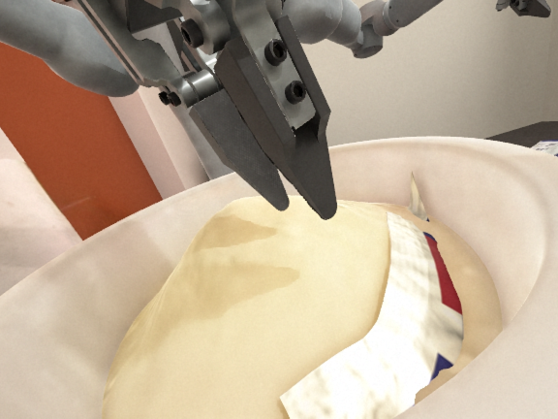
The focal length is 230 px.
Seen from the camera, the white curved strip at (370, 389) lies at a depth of 7.5cm.
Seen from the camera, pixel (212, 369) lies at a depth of 9.5cm.
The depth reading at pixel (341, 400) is 7.5cm.
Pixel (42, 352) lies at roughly 10.6cm from the camera.
